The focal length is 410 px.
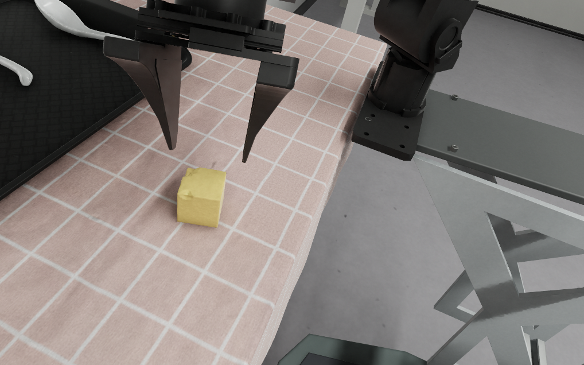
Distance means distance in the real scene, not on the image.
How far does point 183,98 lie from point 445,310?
622 millimetres

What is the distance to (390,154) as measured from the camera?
0.443 meters

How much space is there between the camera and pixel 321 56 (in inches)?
23.41

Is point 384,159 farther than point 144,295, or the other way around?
point 384,159

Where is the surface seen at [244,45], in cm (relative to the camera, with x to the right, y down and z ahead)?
(-2.7, -7.5, 22.1)

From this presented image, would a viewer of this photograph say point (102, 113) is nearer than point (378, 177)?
Yes

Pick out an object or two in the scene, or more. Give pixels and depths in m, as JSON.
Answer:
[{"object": "yellow cube", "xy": [193, 201], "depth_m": 0.316}]

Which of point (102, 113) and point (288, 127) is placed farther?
point (288, 127)

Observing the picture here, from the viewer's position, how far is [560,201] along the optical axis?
5.537 feet

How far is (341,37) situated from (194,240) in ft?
1.512

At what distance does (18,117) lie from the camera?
0.380 meters

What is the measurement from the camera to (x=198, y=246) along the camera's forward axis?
32.3 centimetres

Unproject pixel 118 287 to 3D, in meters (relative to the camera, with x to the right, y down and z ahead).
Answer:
(-0.123, 0.074, 0.285)

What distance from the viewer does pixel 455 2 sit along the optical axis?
38.8cm

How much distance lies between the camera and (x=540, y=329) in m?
0.730

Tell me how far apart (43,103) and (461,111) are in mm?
486

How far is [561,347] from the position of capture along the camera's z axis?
120.6 centimetres

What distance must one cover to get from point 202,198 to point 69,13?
0.377 m
